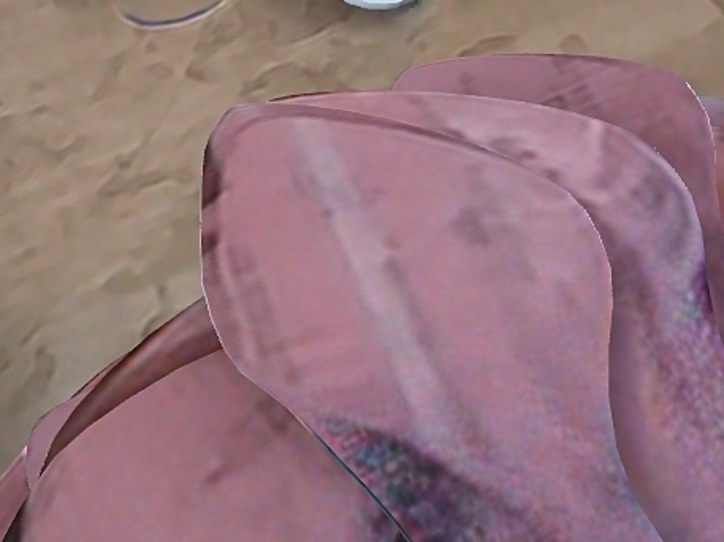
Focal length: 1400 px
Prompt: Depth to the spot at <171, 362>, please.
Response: The spot at <171, 362> sits about 349 mm away.

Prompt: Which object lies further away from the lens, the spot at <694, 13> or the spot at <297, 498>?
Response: I think the spot at <694, 13>.

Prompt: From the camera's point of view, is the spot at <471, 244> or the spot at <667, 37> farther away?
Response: The spot at <667, 37> is further away.

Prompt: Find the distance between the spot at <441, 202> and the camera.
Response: It's roughly 332 mm from the lens.

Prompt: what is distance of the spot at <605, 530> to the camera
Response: Somewhere near 297 mm.

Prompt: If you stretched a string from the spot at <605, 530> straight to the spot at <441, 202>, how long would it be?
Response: Straight line: 87 mm.

